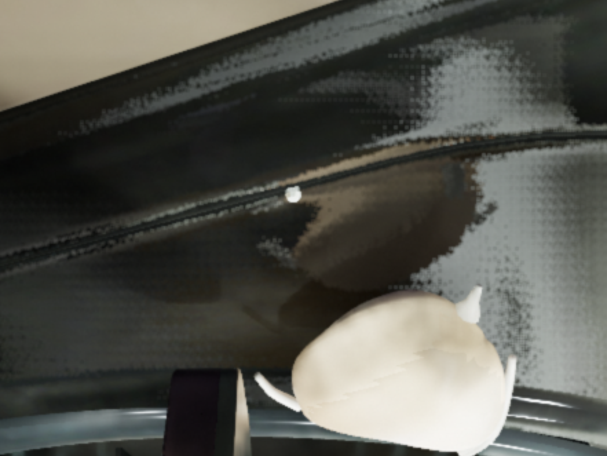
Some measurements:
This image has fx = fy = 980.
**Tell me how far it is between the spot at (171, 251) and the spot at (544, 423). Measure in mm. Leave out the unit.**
79

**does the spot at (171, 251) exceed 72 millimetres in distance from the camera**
Yes.

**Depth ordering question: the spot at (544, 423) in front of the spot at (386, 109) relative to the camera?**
No.

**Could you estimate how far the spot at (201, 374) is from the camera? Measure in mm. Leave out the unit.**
105

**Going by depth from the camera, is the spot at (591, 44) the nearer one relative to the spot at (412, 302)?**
Yes.

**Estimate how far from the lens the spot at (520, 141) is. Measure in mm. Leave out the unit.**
99

